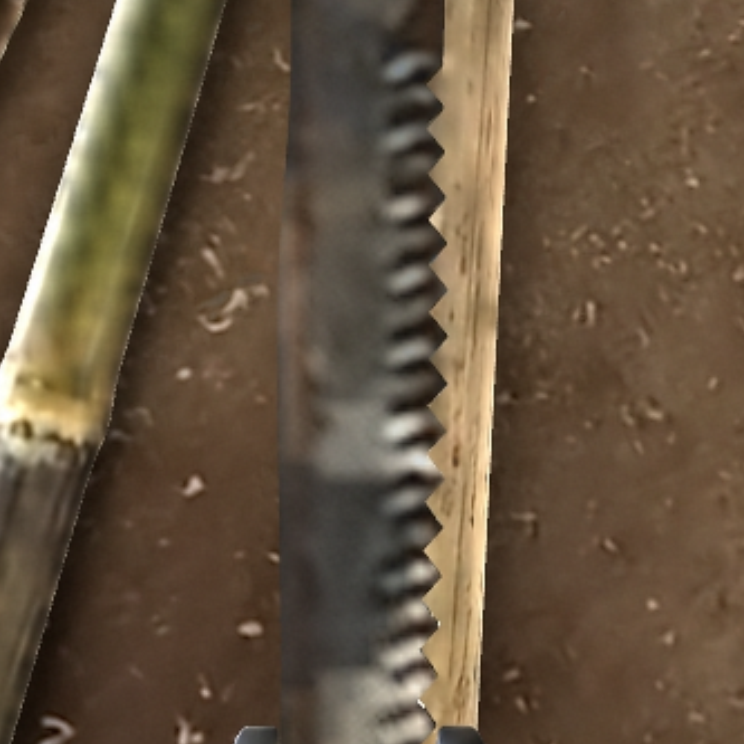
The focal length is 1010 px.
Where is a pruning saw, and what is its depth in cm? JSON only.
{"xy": [331, 220], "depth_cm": 11.9}
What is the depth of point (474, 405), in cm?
22.6
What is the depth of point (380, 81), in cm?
12.0
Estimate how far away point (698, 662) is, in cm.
23.5
